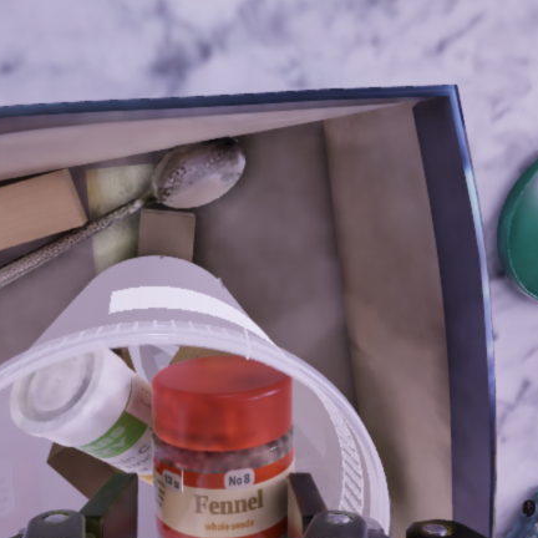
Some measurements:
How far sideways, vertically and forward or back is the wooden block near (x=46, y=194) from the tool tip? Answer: left by 0.077 meters, then up by 0.111 meters, then forward by 0.059 meters
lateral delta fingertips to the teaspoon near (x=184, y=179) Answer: left by 0.019 meters
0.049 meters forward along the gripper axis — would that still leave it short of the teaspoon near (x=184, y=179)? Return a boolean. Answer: true
